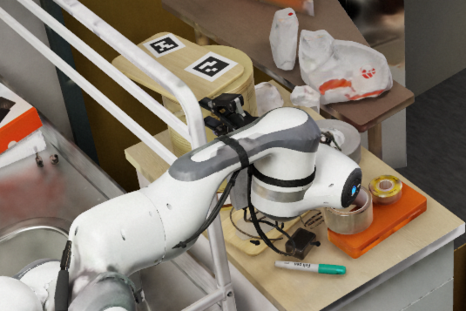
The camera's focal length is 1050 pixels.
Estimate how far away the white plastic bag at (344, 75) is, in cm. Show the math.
Physical size: about 22.8 cm
Opposite edges: (300, 68), (392, 83)
Size in the image = sqrt((392 - 300)^2 + (83 - 68)^2) = 93 px
Distance from the camera = focal length * physical size / size in the image = 1050 * 22.8 / 93 = 257.4 cm
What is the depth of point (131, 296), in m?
1.401
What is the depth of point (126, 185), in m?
3.298
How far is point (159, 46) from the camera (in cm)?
205.7
